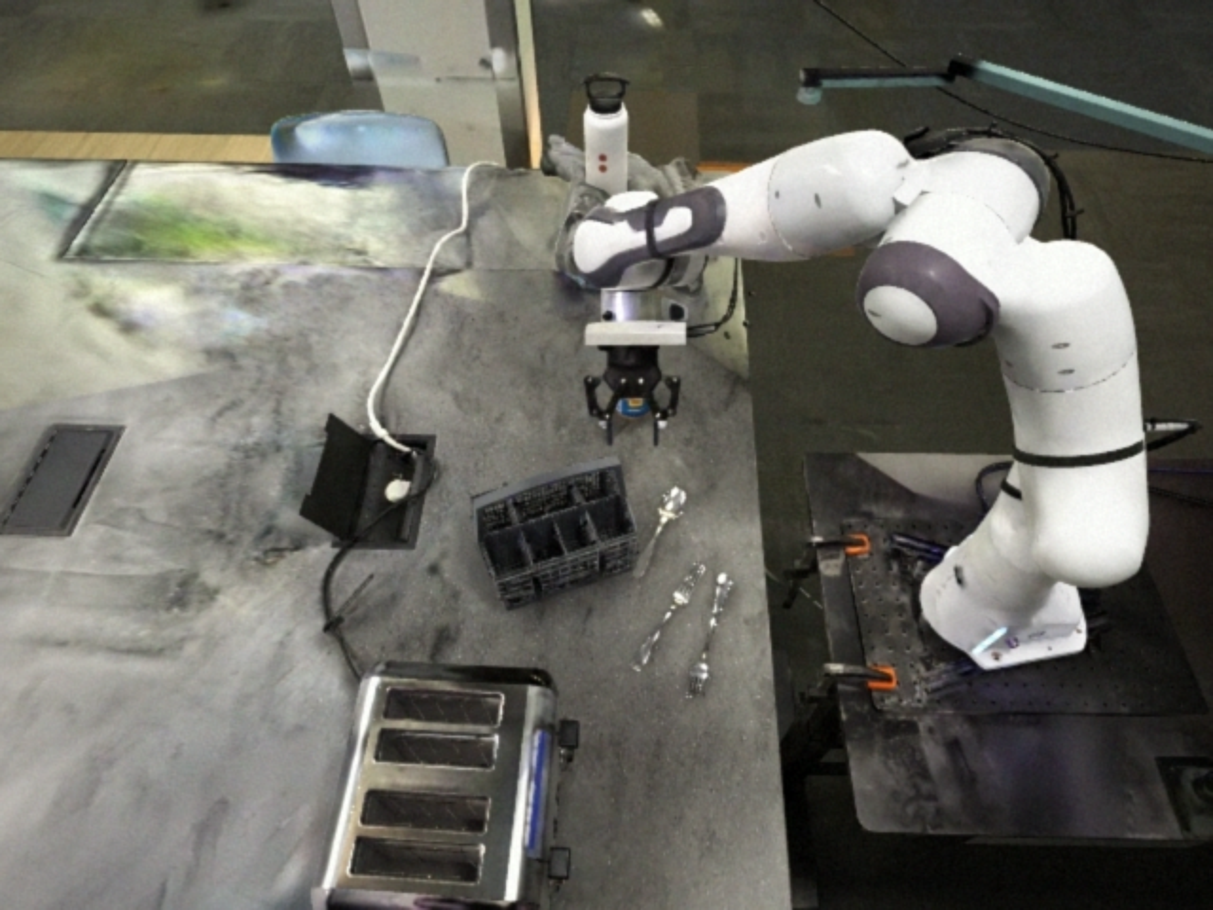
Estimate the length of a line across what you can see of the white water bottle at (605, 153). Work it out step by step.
Physical size ≈ 16.3 cm
Edges: (605, 116), (605, 191)
Size in the image = 191 - 116 = 75 px
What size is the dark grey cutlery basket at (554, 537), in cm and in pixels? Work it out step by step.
Physical size ≈ 23.1 cm
Edges: (481, 554), (630, 509)
Size in the image = √((630 - 481)² + (554 - 509)²) = 156 px
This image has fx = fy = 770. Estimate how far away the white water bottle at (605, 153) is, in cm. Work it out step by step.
Distance = focal length · physical size / size in the image = 770 · 16.3 / 75 = 167.3 cm
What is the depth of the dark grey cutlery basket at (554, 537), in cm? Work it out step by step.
Distance = focal length · physical size / size in the image = 770 · 23.1 / 156 = 114.0 cm
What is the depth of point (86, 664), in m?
1.127
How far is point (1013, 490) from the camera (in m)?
0.913
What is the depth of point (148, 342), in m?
1.499
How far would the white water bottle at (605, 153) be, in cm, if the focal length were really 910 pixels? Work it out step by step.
Distance = focal length · physical size / size in the image = 910 · 16.3 / 75 = 197.8 cm
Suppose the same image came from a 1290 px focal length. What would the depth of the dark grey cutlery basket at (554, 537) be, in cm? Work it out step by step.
Distance = focal length · physical size / size in the image = 1290 · 23.1 / 156 = 191.0 cm
